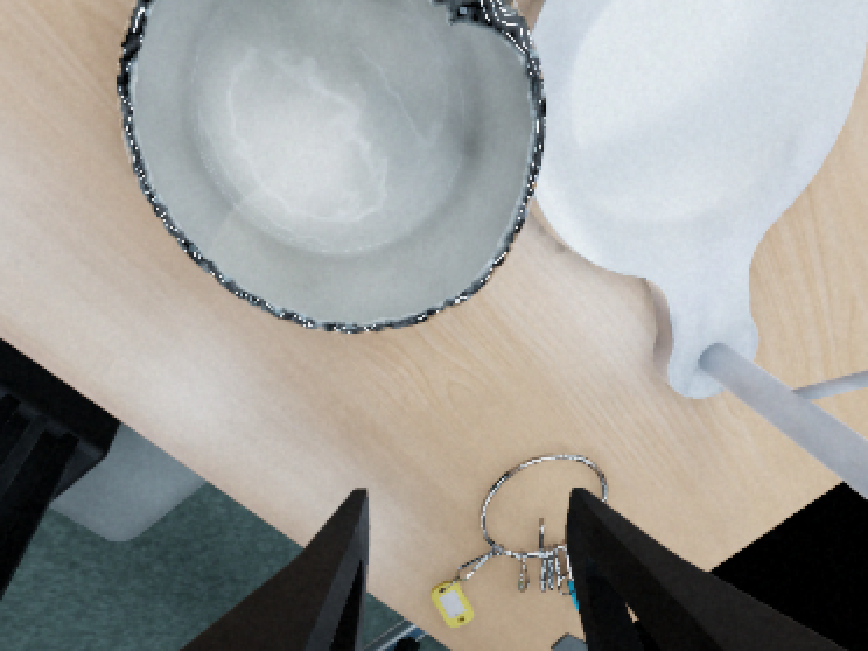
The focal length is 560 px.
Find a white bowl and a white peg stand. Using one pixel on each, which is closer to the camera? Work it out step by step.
White bowl: at (318, 33), depth ≈ 21.2 cm
White peg stand: at (701, 17), depth ≈ 23.8 cm
Compare the depths: 21.2 < 23.8
Closer: white bowl
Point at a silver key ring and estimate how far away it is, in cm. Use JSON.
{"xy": [453, 610], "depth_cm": 39.7}
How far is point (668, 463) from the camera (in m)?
0.383
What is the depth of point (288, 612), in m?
0.074
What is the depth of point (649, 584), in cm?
8.4
